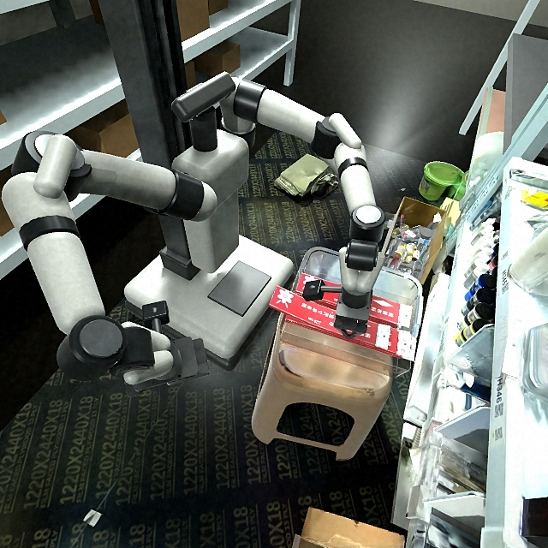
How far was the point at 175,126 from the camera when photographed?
81.0 cm

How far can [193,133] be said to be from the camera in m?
0.76

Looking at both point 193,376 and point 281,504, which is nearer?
point 193,376

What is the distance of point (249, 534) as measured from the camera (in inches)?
36.51

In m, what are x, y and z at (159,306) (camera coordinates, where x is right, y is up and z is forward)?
(-0.200, -0.058, 0.579)

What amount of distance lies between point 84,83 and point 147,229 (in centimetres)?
63.1

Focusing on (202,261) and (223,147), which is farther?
(202,261)

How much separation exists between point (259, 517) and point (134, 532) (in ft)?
1.13

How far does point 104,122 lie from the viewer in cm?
129.2

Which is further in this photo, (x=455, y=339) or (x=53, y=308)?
(x=455, y=339)

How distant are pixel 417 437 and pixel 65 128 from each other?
1528 millimetres

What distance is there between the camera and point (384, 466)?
1054 mm

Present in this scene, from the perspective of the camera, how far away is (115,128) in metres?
1.31

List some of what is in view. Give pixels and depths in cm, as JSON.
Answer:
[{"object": "beige plastic stool", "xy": [369, 389], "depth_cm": 74.2}, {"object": "cardboard box", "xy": [422, 209], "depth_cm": 155.4}, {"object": "clear tray", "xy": [394, 370], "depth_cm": 72.5}, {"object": "red box", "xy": [281, 297], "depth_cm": 78.5}, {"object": "green tub", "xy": [447, 181], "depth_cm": 180.9}]

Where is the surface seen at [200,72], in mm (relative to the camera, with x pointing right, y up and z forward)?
(-435, 1198, 1970)

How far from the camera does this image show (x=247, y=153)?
2.797 feet

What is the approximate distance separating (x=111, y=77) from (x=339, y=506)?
64.63 inches

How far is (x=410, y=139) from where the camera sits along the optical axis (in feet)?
7.52
